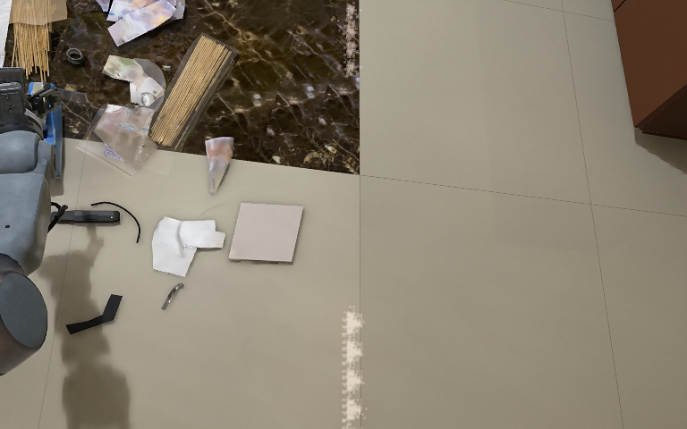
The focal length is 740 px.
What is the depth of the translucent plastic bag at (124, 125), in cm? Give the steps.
Actual span ≈ 15.0 cm
Edges: (103, 163), (136, 105)
Span in the image = √((136 − 103)² + (163 − 105)²) = 67 px
Distance = focal length × actual span / span in the image = 740 × 15.0 / 67 = 165.7 cm
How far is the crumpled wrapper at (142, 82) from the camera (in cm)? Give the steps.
Actual span ≈ 14.2 cm
Edges: (105, 64), (164, 93)
Span in the image = √((164 − 105)² + (93 − 64)²) = 66 px
Distance = focal length × actual span / span in the image = 740 × 14.2 / 66 = 159.2 cm
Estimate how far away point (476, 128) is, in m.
1.842
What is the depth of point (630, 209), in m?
1.866
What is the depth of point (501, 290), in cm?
167.6
